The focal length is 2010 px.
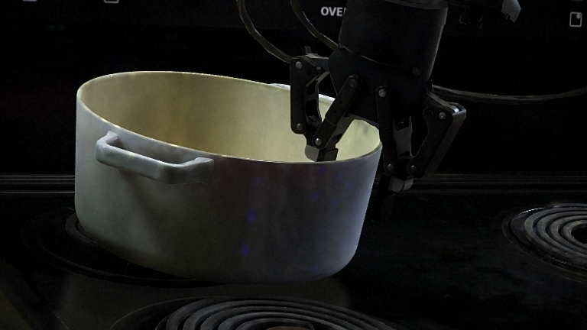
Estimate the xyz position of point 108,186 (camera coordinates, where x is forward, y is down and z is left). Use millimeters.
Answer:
(1513, 16, 139)

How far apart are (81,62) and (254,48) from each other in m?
0.155

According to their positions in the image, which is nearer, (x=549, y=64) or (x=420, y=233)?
(x=420, y=233)

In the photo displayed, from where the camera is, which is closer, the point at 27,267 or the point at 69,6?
the point at 27,267

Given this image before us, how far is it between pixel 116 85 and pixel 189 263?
0.215 metres

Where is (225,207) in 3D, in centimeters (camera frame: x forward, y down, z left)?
(148.0, 3.1, 5.0)

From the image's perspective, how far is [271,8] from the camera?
69.66 inches

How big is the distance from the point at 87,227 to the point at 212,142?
7.61 inches

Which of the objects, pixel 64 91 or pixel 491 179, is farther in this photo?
pixel 491 179

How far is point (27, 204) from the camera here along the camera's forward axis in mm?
1687

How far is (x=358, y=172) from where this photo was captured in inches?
60.13

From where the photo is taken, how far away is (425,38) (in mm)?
1468

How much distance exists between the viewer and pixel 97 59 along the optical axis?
1.739 metres

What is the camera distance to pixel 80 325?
1433mm

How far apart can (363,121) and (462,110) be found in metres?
0.165

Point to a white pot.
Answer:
[192,209]

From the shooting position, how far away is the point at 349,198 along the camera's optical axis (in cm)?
153.1

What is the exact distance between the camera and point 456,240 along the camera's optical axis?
69.00 inches
